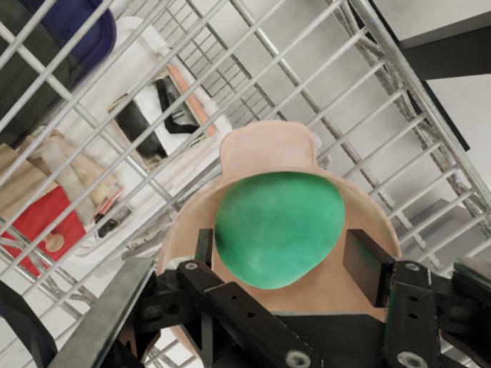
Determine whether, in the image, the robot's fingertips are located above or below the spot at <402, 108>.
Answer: Below.
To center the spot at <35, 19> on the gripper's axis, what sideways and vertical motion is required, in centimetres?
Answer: 12.8 centimetres left, 11.4 centimetres up.
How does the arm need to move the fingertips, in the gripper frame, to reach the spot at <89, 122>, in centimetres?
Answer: 10.8 centimetres left, 6.1 centimetres up, 3.1 centimetres forward.
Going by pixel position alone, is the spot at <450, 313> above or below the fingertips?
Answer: Below.
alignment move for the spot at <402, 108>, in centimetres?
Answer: 8.4 centimetres right, 6.9 centimetres up.
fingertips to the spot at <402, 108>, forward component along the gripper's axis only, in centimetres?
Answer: 5.0 centimetres.
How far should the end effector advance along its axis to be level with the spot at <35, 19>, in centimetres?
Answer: 2.8 centimetres.
